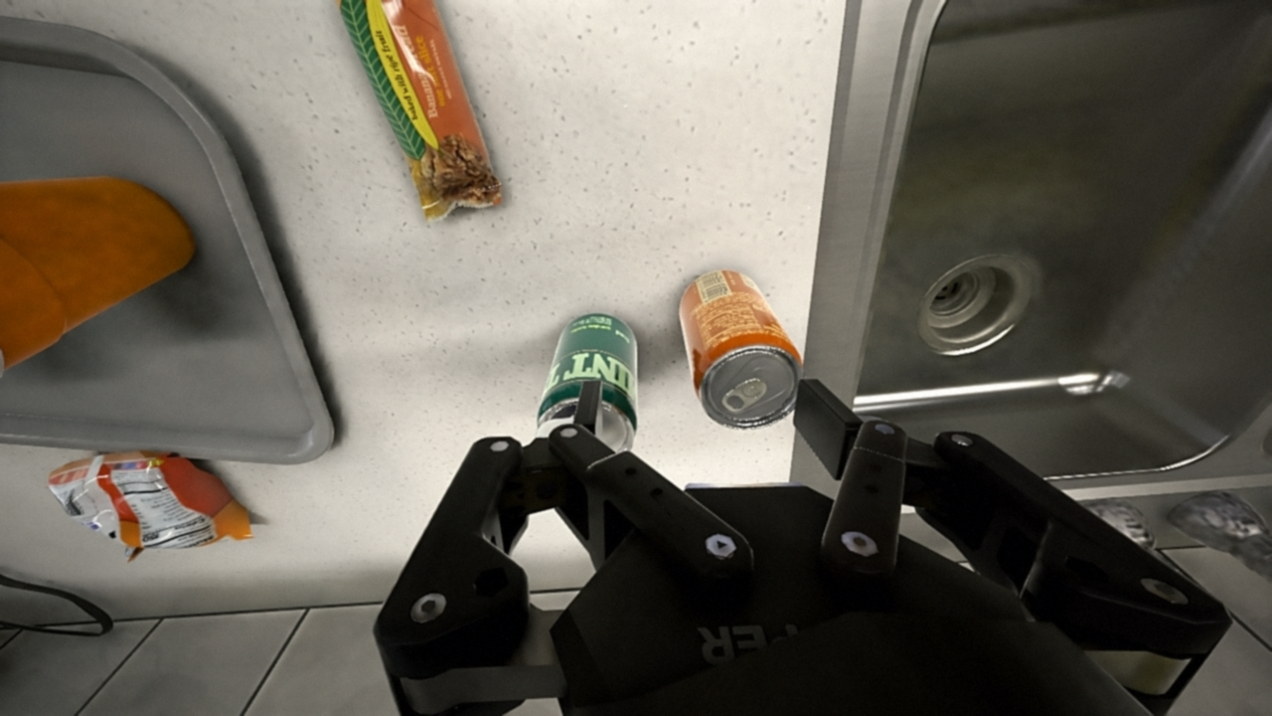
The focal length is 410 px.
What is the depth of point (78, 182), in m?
0.225
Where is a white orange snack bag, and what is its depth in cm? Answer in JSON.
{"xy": [172, 489], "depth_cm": 34.7}
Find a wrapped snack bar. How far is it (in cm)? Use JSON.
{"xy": [433, 153], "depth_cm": 22.1}
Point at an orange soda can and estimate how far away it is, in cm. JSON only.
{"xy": [753, 345], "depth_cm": 19.8}
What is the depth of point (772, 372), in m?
0.209
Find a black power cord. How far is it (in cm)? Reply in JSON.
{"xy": [104, 625], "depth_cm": 50.8}
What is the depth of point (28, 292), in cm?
18.6
